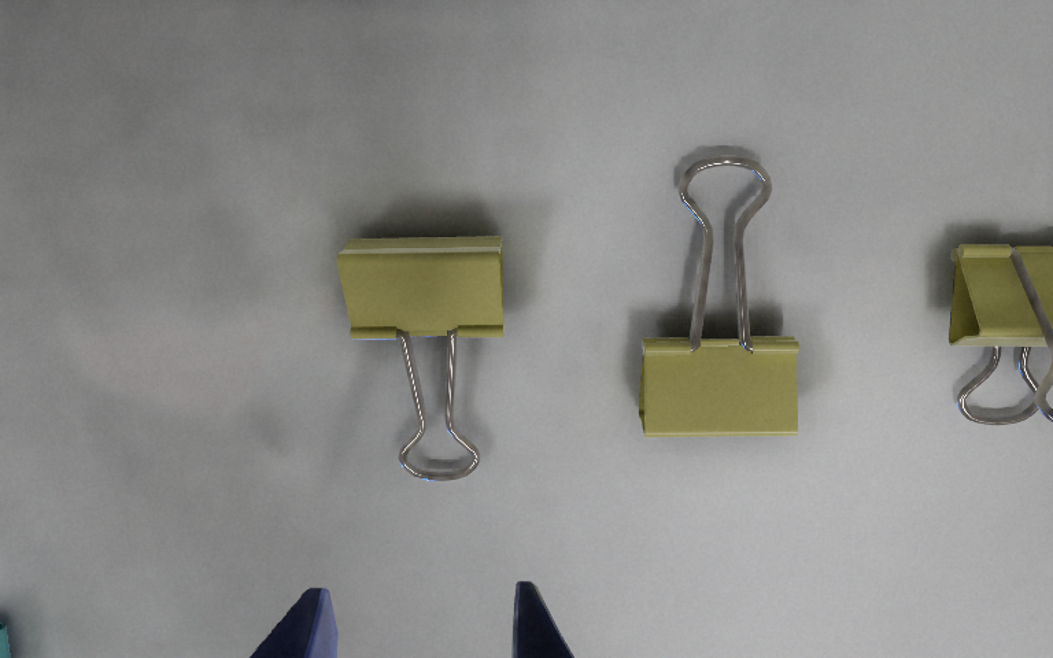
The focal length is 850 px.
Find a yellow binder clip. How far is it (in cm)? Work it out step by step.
Pixel: (678, 377)
Edges: (719, 156), (719, 437)
Apparent size = 437 - 156 = 281 px
Physical size ≈ 4.6 cm
Distance = focal length * physical size / apparent size = 850 * 4.6 / 281 = 13.9 cm
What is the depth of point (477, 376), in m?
0.150
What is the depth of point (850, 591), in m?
0.164
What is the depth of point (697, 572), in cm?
16.3
